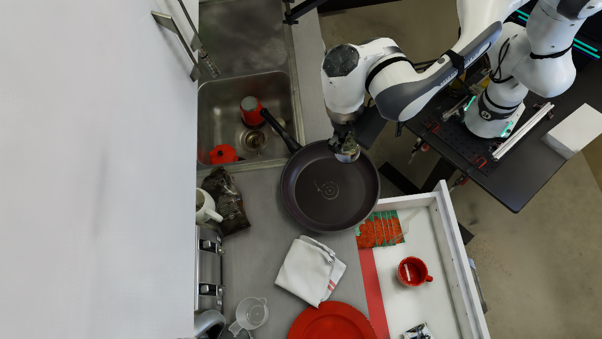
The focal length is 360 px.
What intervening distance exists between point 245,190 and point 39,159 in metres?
0.904

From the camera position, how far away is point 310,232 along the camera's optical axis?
1130mm

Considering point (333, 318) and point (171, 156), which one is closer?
point (171, 156)

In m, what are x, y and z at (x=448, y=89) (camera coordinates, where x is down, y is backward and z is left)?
(-0.306, -1.383, -0.569)

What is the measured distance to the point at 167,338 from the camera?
49.0cm

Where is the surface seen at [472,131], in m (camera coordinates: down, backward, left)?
(-0.136, -1.286, -0.615)

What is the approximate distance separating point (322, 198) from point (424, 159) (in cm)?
122.9

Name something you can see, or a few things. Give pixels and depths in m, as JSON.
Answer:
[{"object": "white tea towel", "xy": [318, 266], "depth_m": 1.030}, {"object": "dark coffee bag", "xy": [234, 202], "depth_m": 1.169}, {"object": "dark frying pan", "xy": [338, 191], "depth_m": 1.167}, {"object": "red container", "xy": [250, 115], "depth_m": 1.434}, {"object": "white box", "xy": [587, 130], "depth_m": 1.231}]

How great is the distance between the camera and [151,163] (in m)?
0.514

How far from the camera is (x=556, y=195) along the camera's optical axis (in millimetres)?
2012

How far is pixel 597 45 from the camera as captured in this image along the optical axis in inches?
50.48

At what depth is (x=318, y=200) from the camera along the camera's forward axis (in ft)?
3.811

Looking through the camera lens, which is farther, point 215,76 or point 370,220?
point 370,220

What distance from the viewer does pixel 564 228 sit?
1.937 m

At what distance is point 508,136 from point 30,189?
140.7cm

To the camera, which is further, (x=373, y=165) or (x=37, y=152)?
(x=373, y=165)

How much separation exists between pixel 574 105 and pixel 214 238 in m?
1.366

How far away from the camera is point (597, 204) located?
1967 millimetres
